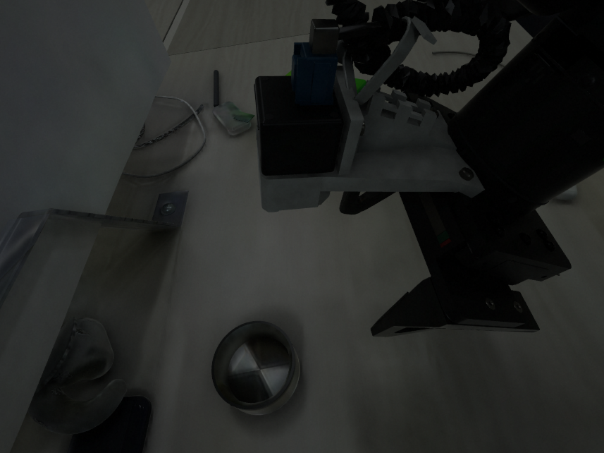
farther from camera: the translucent flat case @ column 230, row 123 or the spot at column 100, row 282?
translucent flat case @ column 230, row 123
depth from camera for the spot at column 272, row 428
Report lengths in millimeters. Digits only.
270
So how far away from us is the spot at column 349, row 418 in this picture, in millimeters? Digits only.
268
From where this photo was taken, how far away is the spot at column 28, row 369, in millimeters? Digits only.
211
How far does the spot at column 325, row 68 lie from the point of view of this shot, in millimeters? Digits only.
102
Work out how far the spot at column 115, row 243 is from the camera's viewpoint. Report lengths in millimeters. Digits only.
418
Is distance camera to the spot at column 141, row 207 smaller than 200 millimeters? Answer yes or no.
No.
Can you estimate how far the spot at column 349, row 418 is from the translucent flat case @ column 230, row 123, in millimeters? Digits only.
439
